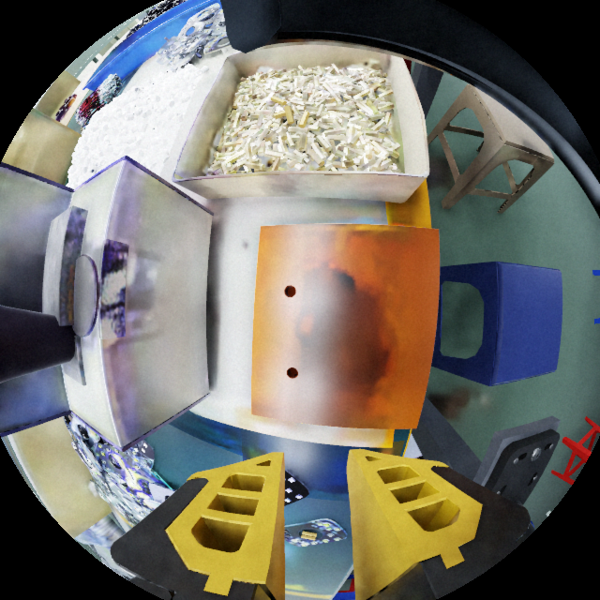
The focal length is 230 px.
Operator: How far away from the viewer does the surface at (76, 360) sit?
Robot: I'd say 61 mm.
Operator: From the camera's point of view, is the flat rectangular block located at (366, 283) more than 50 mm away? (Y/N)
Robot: Y.
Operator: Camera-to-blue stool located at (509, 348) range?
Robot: The blue stool located at (509, 348) sits about 345 mm away.
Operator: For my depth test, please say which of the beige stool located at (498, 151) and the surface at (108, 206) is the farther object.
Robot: The beige stool located at (498, 151), I'd say.
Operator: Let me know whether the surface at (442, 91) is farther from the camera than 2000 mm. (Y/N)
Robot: N.
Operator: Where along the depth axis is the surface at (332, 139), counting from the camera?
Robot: Somewhere near 114 mm.
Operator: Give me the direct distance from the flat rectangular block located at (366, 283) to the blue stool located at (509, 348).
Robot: About 503 mm, straight-line.
